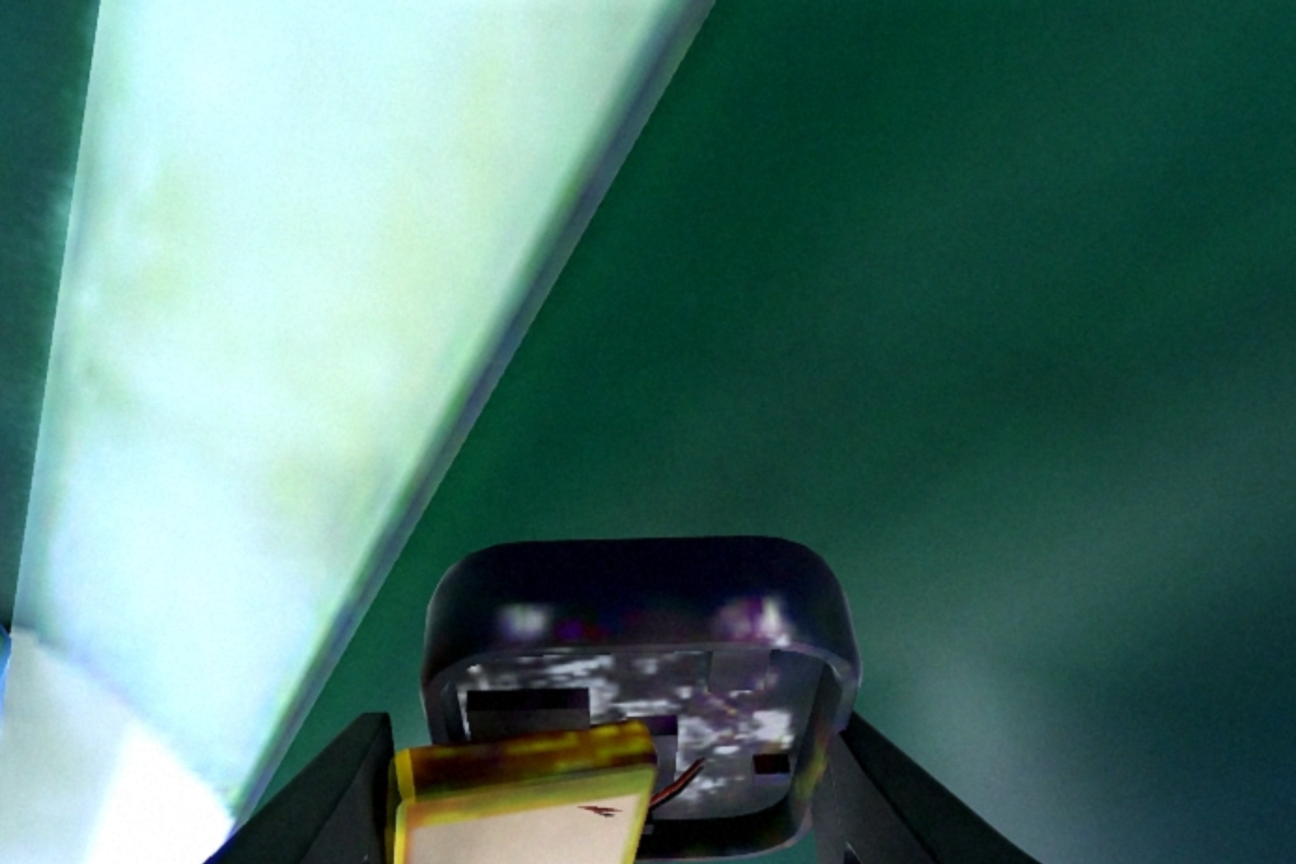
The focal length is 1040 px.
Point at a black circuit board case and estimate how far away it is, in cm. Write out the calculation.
Location: (609, 691)
Edges: (423, 715), (849, 715)
Size in pixels = 849 - 423 = 426 px
Actual size ~ 4.1 cm
Distance = focal length * actual size / size in pixels = 1040 * 4.1 / 426 = 10.0 cm
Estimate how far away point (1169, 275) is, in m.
0.115
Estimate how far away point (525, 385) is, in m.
0.124
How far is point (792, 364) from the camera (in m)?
0.123
